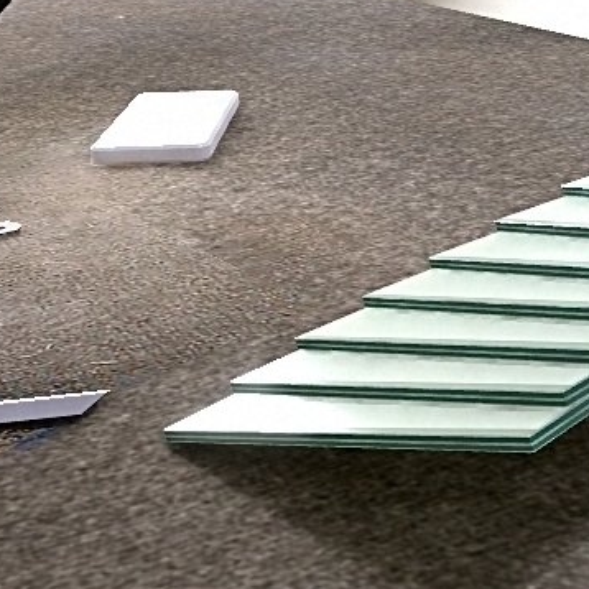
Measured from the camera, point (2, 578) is 36 centimeters away.
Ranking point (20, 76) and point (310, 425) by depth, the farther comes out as point (20, 76).
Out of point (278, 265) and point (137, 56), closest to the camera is point (278, 265).
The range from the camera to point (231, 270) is 58 centimeters.
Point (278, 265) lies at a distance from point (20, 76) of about 53 centimeters.
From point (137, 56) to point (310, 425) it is 77 centimeters.
